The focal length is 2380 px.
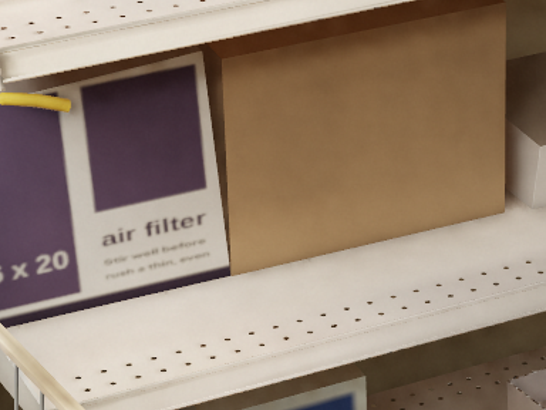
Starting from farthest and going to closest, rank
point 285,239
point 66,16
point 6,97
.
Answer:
point 285,239 > point 6,97 > point 66,16

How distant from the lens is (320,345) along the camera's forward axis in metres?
2.313

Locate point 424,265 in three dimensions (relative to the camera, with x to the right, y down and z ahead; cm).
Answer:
(15.5, 6.2, 243.7)

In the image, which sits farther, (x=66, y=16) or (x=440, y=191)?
(x=440, y=191)

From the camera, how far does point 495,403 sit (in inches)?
111.21

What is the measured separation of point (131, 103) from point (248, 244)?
0.205 metres

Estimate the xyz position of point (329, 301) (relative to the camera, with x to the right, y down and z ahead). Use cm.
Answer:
(5.6, 9.6, 238.0)

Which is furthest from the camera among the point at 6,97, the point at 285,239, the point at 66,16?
the point at 285,239

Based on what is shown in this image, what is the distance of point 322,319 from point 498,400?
54.4 centimetres

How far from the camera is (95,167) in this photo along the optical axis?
233.7 cm

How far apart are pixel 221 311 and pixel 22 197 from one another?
229mm

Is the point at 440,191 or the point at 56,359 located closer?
the point at 56,359

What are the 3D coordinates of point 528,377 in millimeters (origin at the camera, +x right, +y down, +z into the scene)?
(291, 197, 2717)

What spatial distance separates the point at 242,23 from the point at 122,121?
22.8cm

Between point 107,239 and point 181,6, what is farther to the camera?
point 107,239

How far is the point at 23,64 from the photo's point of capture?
208.9cm

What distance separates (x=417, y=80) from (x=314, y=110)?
4.50 inches

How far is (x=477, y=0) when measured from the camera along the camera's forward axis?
2.445 metres

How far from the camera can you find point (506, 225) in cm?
250.7

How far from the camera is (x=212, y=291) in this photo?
2.411m

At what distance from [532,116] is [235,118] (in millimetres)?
371

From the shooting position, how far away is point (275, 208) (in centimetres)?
242.5

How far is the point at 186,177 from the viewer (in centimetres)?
237.8
